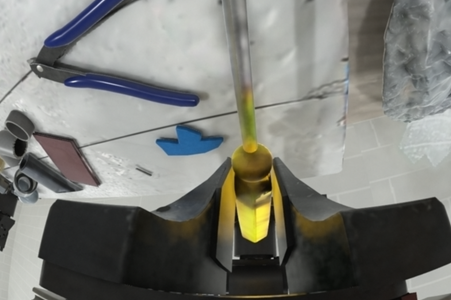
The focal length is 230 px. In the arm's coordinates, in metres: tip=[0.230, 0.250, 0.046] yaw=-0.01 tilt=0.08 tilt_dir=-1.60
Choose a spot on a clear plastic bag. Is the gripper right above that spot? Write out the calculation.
Clear plastic bag: pixel (414, 64)
Where the gripper would land: (251, 117)
Gap right in the image ≈ 0.251 m
Gap up in the image ≈ -0.058 m (as if seen from straight overhead; perspective puts the point's pixel above the landing spot)
Image right, in the arm's axes = (cos(yaw), sin(yaw)) = (cos(-0.01), sin(-0.01)) = (1.000, -0.010)
Image up, in the arm's axes = (-sin(yaw), cos(yaw)) = (0.010, 1.000)
Move = gap right · image right + gap up · image up = 0.251 · (1.000, -0.010) + (-0.058) · (0.010, 1.000) = (0.250, -0.061) m
New position = tip + move = (0.230, 0.250) + (0.250, -0.061) = (0.480, 0.189) m
Distance to move = √(0.250² + (-0.061)²) = 0.257 m
Lined up (within 0.02 m)? 0.257 ≥ 0.02, so no
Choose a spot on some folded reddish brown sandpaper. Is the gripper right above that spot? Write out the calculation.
Folded reddish brown sandpaper: pixel (63, 150)
Where the gripper would land: (251, 117)
Gap right in the image ≈ -0.193 m
Gap up in the image ≈ -0.031 m
Image right, in the arm's axes = (cos(yaw), sin(yaw)) = (cos(-0.01), sin(-0.01)) = (1.000, -0.010)
Image up, in the arm's axes = (-sin(yaw), cos(yaw)) = (0.010, 1.000)
Move = gap right · image right + gap up · image up = -0.193 · (1.000, -0.010) + (-0.031) · (0.010, 1.000) = (-0.193, -0.029) m
New position = tip + move = (0.230, 0.250) + (-0.193, -0.029) = (0.037, 0.221) m
Distance to move = √((-0.193)² + (-0.029)²) = 0.195 m
Lined up (within 0.02 m)? 0.195 ≥ 0.02, so no
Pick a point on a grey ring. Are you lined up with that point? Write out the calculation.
Grey ring: pixel (13, 124)
Where the gripper would land: (251, 117)
Gap right in the image ≈ -0.238 m
Gap up in the image ≈ 0.017 m (as if seen from straight overhead; perspective puts the point's pixel below the landing spot)
Image right, in the arm's axes = (cos(yaw), sin(yaw)) = (cos(-0.01), sin(-0.01)) = (1.000, -0.010)
Image up, in the arm's axes = (-sin(yaw), cos(yaw)) = (0.010, 1.000)
Move = gap right · image right + gap up · image up = -0.238 · (1.000, -0.010) + 0.017 · (0.010, 1.000) = (-0.238, 0.019) m
New position = tip + move = (0.230, 0.250) + (-0.238, 0.019) = (-0.008, 0.269) m
Distance to move = √((-0.238)² + 0.019²) = 0.239 m
Lined up (within 0.02 m)? 0.239 ≥ 0.02, so no
